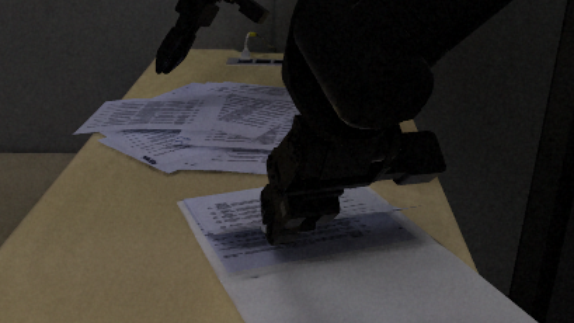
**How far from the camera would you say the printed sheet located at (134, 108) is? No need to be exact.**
1.37 m

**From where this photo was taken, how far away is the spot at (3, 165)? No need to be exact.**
1.90 m

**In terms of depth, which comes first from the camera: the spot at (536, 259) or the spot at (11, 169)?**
the spot at (536, 259)

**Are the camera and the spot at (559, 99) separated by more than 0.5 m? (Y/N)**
Y

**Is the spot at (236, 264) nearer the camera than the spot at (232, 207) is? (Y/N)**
Y

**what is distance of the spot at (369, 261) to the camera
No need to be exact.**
0.85 m

